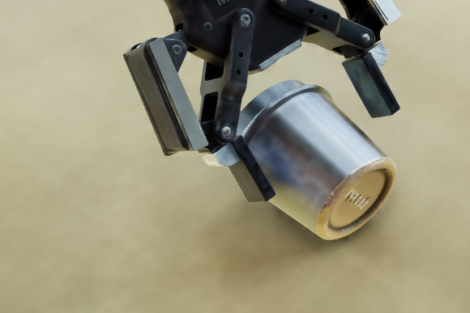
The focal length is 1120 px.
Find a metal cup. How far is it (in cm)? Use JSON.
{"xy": [339, 181], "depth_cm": 57.4}
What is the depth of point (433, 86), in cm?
70.3
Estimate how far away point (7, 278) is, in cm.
62.2
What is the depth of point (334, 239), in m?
0.615
